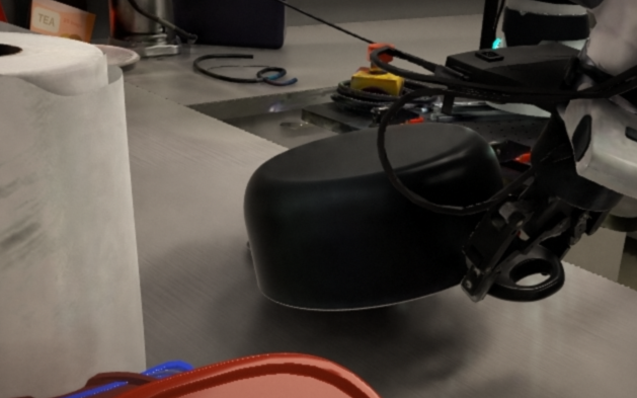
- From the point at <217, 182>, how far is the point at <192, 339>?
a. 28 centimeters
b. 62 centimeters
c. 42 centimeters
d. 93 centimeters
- c. 42 centimeters
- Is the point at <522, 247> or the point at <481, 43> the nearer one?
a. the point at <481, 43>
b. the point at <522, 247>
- b. the point at <522, 247>
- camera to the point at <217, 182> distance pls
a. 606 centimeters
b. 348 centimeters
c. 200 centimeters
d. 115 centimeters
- d. 115 centimeters
